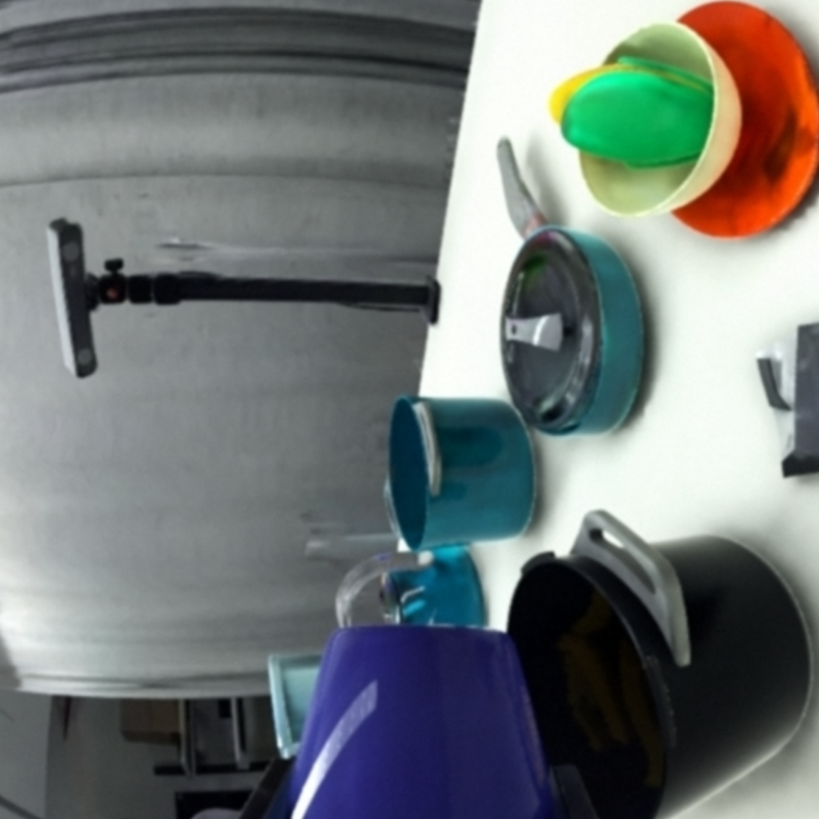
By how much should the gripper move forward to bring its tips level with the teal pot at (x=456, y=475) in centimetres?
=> 20.5 centimeters
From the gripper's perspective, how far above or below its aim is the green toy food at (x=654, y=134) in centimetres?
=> up 20.8 centimeters
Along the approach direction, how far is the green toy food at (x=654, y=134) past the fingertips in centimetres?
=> 2.3 centimeters
